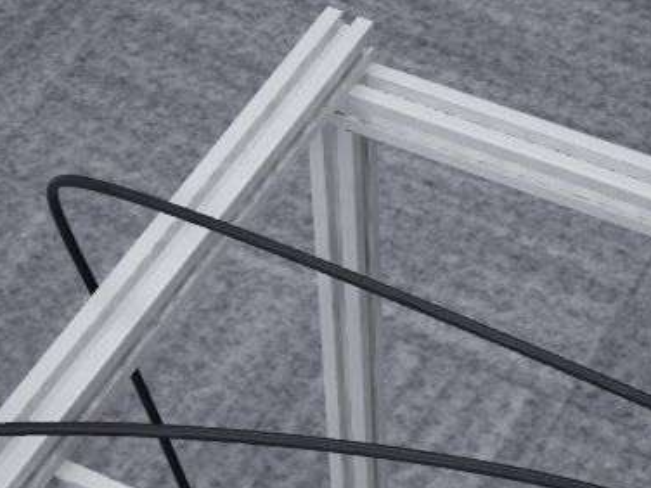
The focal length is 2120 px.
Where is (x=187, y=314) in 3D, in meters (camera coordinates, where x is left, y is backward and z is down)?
(0.100, -1.546, 0.051)

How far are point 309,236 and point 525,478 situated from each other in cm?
100.9

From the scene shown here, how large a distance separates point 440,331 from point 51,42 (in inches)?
17.70

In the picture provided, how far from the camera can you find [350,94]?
0.79 meters

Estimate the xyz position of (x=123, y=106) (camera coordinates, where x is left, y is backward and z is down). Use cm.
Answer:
(16.2, -169.9, -11.0)

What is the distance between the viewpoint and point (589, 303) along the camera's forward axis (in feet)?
5.04

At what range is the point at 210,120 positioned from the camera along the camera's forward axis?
5.527 feet

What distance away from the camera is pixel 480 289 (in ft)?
5.09

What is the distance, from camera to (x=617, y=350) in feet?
4.94

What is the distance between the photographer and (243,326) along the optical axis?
1.54 metres

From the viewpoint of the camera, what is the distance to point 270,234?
5.240ft

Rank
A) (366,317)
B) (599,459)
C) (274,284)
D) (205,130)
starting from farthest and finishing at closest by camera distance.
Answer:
(205,130)
(274,284)
(599,459)
(366,317)

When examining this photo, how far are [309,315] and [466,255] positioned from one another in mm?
130

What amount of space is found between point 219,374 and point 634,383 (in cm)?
29.4

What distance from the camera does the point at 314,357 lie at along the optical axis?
1.51m

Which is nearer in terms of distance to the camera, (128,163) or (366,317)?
(366,317)

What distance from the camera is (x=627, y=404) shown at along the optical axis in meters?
1.47

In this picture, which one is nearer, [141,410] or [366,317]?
[366,317]

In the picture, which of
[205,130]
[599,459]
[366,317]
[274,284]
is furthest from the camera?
[205,130]

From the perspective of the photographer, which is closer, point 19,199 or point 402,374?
point 402,374

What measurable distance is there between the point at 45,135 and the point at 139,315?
1007mm

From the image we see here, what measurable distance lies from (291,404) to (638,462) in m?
0.24

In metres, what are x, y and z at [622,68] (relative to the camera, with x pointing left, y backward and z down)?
(-0.240, -1.707, -0.142)
